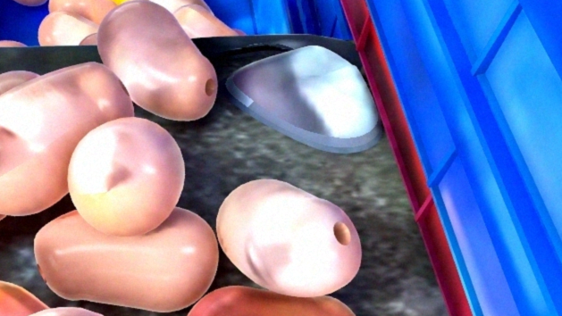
**Please report the distance between the lens and the crate @ (434, 83).**
33.8 cm.

**If I'm looking through this camera, how far away is the surface at (302, 201)?**
35.6 cm.

**The surface at (154, 55) is how far from the camera?**
46.5 cm.

**Which one is closer to the lens, the surface at (348, 288) or the surface at (26, 133), in this image?**
The surface at (26, 133).

**Looking at this photo, what's the depth of the surface at (380, 302)?**
44.3 cm.

**How distant is the surface at (358, 26) from the crate @ (434, 83)?**
24.8 cm.

**Need to know if the surface at (281, 193) is further from the camera than the surface at (358, 26).**
No.

